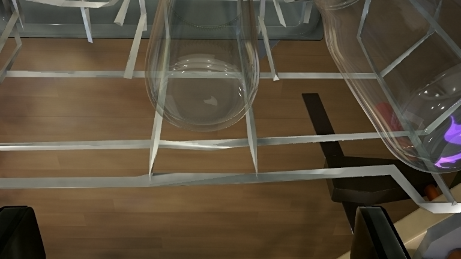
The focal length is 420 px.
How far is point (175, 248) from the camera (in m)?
1.48
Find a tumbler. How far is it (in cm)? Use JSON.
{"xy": [189, 54], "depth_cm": 22.8}
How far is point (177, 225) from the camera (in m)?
1.40
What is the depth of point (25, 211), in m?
0.11
